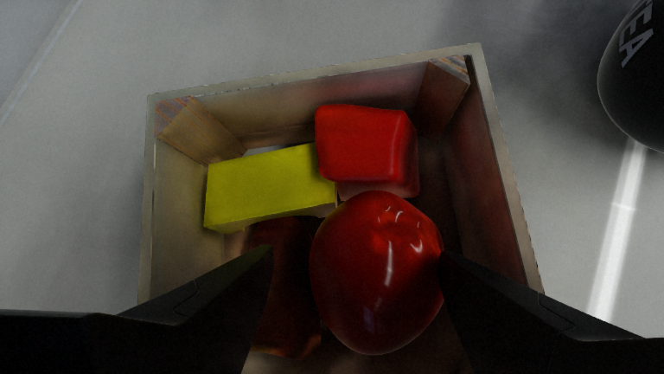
Which is closer to where the photo was taken from, the yellow block @ <296, 188> or the toy tomato @ <377, 272>?
A. the yellow block B. the toy tomato

B

Taking depth into account, what's the distance between point <70, 235> and the red toy @ <355, 141>?
A. 11cm B. 18cm

B

Report the depth value at point <390, 203>.
A. 21cm B. 12cm C. 36cm D. 64cm

B

Seen from the camera, which is farther off, the red toy @ <355, 141> or point <388, 268>?
A. the red toy @ <355, 141> B. point <388, 268>

A

I'd like the distance from the camera to point <70, 235>.
A. 18cm B. 10cm

A

Point <113, 92> is further than point <599, 268> by how much?
A. 11cm B. 6cm

B

